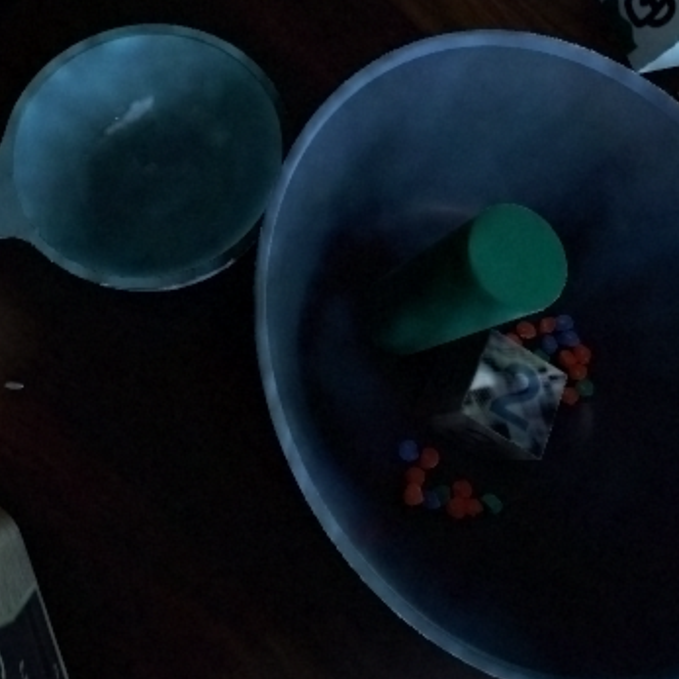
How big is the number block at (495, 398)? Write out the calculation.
Physical span ~ 4.1 cm
Edge pixels: (436, 363), (549, 431)
Span in pixels = sqrt((549 - 436)**2 + (431 - 363)**2) = 132 px
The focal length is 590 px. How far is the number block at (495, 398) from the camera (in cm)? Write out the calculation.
Depth = focal length * physical span / span in pixels = 590 * 4.1 / 132 = 18.3 cm
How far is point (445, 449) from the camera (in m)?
0.20
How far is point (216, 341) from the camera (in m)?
0.20
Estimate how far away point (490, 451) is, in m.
0.19
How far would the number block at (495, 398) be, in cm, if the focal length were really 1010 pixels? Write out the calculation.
Depth = focal length * physical span / span in pixels = 1010 * 4.1 / 132 = 31.4 cm
